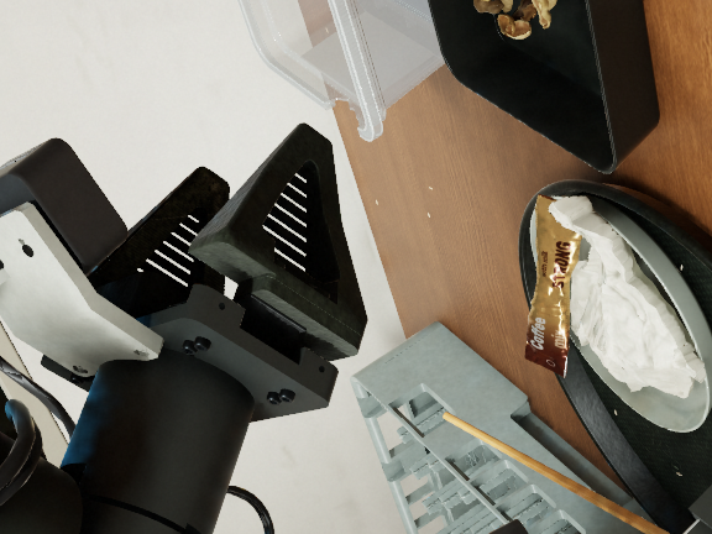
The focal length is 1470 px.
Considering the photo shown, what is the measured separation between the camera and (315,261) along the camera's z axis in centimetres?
52.7

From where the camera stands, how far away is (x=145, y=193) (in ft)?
4.321

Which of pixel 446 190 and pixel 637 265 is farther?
pixel 446 190

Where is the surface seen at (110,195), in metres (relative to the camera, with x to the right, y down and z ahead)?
(-0.218, -0.063, 1.299)

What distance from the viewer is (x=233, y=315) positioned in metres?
0.481

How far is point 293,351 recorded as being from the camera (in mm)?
520

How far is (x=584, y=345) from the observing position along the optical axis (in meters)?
1.086

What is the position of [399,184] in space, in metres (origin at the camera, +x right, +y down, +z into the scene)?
(0.040, -0.074, 1.329)

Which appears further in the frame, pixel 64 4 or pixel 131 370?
pixel 64 4

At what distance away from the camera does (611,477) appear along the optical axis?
1.253 metres

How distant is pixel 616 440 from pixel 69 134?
52.3 cm

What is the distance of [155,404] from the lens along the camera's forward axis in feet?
1.602

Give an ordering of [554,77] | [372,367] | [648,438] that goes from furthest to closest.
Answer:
[372,367]
[648,438]
[554,77]

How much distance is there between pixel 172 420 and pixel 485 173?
27.01 inches

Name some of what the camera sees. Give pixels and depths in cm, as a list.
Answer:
- wooden chopstick [559, 477]: 99.9 cm
- food waste shells [519, 17]: 88.9 cm
- white crumpled tissue [623, 343]: 95.8 cm

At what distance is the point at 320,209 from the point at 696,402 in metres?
0.545

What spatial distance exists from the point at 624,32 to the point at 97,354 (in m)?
0.419

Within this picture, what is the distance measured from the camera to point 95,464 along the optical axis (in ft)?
1.577
